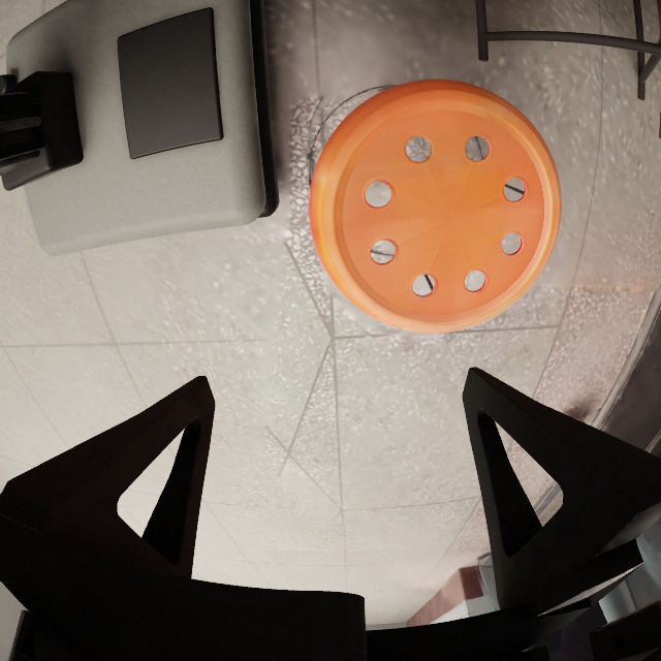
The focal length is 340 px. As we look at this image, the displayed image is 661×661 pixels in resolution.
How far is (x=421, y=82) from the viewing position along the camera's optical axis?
0.254m

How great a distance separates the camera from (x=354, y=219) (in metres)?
0.325

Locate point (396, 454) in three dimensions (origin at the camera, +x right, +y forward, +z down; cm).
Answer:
(21.7, 107.0, 41.2)

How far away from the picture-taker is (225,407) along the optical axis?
95.2cm

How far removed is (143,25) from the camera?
28.8cm

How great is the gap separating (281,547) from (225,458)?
90.5cm

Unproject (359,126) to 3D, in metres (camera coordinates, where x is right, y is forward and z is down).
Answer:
(0.027, 0.272, -0.185)

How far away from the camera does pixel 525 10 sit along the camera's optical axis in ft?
1.225

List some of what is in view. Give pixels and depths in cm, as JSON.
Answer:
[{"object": "orange stool", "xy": [465, 214], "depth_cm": 32.1}]

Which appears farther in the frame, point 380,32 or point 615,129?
point 615,129

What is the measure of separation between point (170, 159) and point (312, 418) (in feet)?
2.527

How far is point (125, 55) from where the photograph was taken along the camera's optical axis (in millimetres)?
306

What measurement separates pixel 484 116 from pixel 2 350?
1.533 metres

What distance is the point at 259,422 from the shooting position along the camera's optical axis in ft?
3.233

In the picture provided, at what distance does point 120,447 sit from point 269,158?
533 millimetres

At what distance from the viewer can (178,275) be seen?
0.716 m

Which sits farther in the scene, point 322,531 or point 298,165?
point 322,531

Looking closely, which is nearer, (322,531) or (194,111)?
(194,111)
